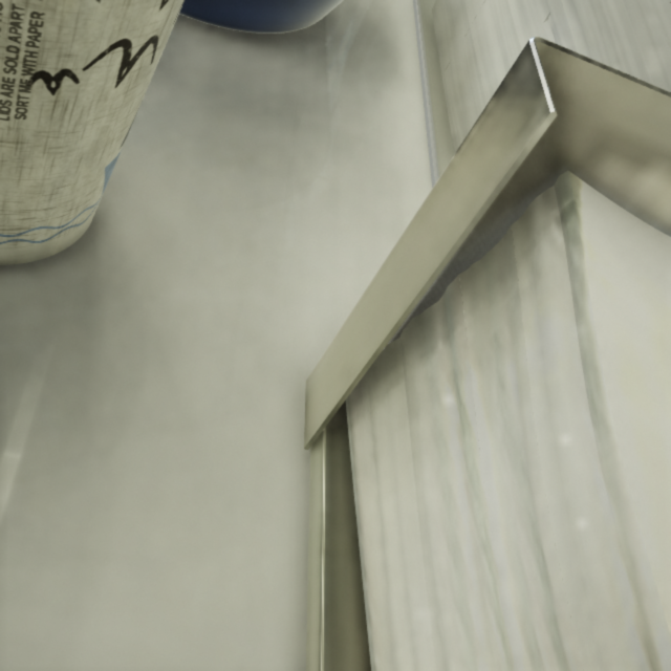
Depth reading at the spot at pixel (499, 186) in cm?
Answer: 13.9 cm
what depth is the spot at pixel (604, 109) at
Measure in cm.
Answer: 15.4 cm
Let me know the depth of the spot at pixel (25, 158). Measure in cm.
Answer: 17.3 cm
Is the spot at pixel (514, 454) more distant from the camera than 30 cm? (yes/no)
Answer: no
